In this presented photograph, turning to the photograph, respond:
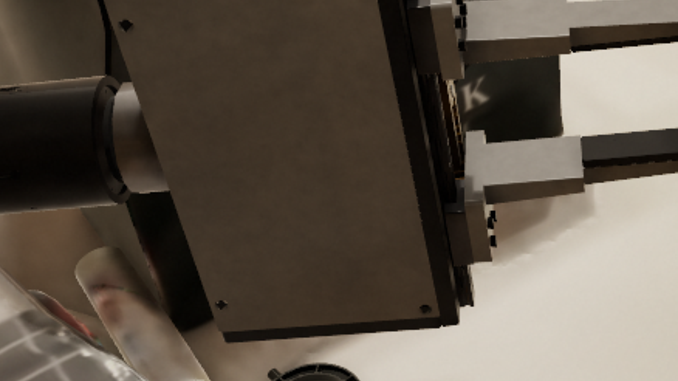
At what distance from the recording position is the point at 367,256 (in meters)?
0.459

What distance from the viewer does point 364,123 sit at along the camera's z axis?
42.2 centimetres

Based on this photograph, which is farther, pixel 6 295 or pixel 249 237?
pixel 6 295

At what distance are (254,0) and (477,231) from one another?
0.359ft

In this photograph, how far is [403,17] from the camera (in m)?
0.400

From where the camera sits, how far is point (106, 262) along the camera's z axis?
0.843 metres

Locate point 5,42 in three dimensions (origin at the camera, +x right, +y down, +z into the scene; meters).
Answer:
(-0.213, -0.094, 0.912)

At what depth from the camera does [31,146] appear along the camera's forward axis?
1.465 feet

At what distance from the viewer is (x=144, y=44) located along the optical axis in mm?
410

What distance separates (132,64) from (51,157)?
50 mm

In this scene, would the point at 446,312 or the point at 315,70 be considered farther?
the point at 446,312

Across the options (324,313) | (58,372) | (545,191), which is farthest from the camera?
(58,372)

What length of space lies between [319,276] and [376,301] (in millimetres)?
22

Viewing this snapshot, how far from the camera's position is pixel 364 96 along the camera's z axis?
416 millimetres

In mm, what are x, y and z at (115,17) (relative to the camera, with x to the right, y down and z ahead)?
(-64, -49, 404)

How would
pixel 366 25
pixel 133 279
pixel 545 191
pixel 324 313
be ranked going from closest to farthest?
1. pixel 366 25
2. pixel 545 191
3. pixel 324 313
4. pixel 133 279

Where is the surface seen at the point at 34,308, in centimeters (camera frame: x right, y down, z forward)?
(-16.1, 6.3, 75.4)

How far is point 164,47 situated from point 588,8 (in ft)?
0.411

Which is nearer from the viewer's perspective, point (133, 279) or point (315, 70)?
point (315, 70)

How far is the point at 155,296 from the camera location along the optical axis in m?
0.825

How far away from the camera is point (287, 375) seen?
78.6 centimetres

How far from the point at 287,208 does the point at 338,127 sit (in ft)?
0.123

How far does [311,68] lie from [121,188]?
0.095 meters
